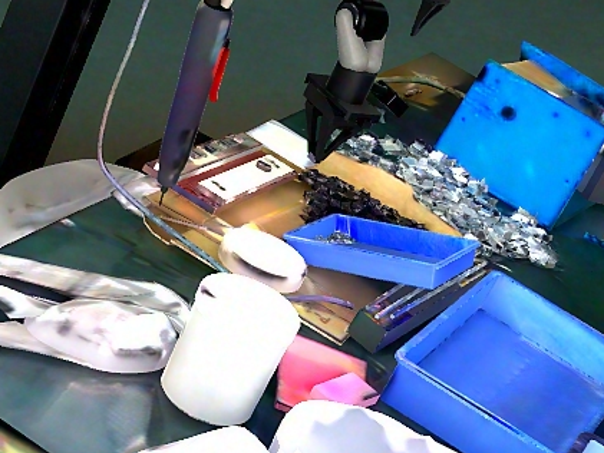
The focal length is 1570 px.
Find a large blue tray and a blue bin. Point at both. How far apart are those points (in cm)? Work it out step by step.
Large blue tray: at (534, 376), depth ≈ 202.9 cm
Blue bin: at (412, 257), depth ≈ 205.8 cm
Offset in the image plane ≈ 22.2 cm
Depth offset = 205.8 - 202.9 = 2.9 cm
Straight-line distance = sqrt(offset in the image plane^2 + depth offset^2) = sqrt(22.2^2 + 2.9^2) = 22.4 cm
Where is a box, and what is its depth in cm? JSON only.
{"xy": [576, 161], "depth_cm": 249.9}
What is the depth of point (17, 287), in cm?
163.8
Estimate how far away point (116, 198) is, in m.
1.918
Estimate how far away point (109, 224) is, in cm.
185.4
